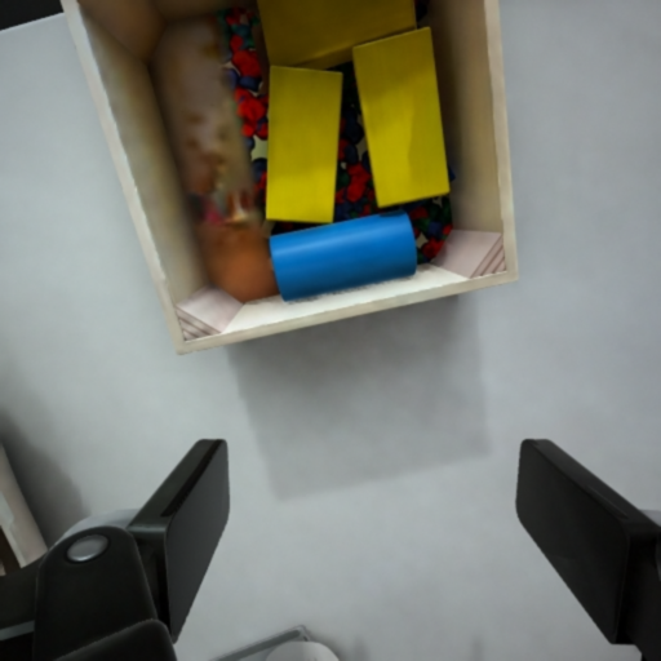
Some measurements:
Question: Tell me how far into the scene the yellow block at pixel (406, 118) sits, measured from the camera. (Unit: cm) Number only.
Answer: 15.9

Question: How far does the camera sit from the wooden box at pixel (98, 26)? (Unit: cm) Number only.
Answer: 13.4

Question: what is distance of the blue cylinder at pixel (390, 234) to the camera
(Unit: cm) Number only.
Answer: 16.8

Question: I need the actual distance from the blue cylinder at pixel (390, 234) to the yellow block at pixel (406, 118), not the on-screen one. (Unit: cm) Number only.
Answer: 4.4

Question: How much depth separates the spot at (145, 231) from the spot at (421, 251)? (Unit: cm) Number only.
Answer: 5.9

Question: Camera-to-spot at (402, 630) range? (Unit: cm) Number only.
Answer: 27.7

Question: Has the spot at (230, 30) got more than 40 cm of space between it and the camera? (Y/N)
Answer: N.

